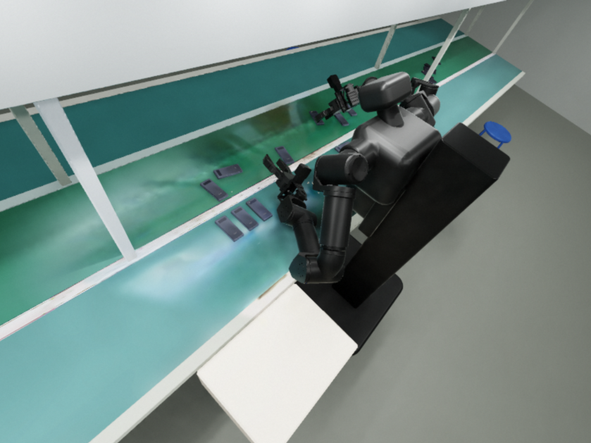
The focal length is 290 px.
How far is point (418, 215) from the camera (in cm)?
94.4
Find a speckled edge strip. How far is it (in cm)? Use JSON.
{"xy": [151, 246], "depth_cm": 97.9}
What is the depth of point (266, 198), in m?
1.235
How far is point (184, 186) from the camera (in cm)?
115.1
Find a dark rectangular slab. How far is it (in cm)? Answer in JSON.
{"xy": [230, 232], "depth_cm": 108.5}
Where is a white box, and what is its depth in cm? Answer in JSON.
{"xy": [296, 373], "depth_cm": 91.5}
